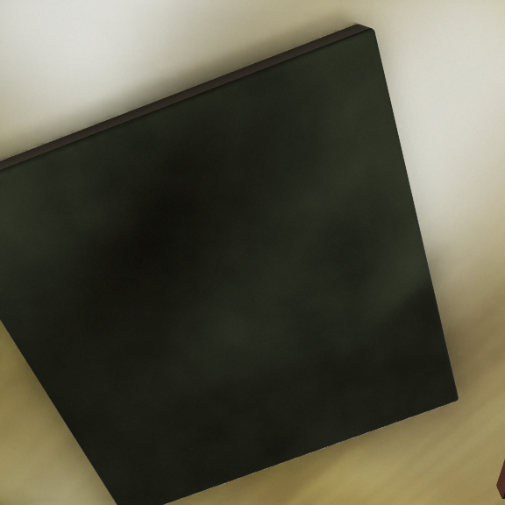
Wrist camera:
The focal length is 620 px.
Work out how far the gripper fingertips are from point (413, 121). In cm, please.
5.7

Tell me how far into the scene the black insert card sits, measured from the camera. In cm, please.
11.2

Is point (277, 130) still farther away than 4 cm along the line the tool tip is pointing?
no

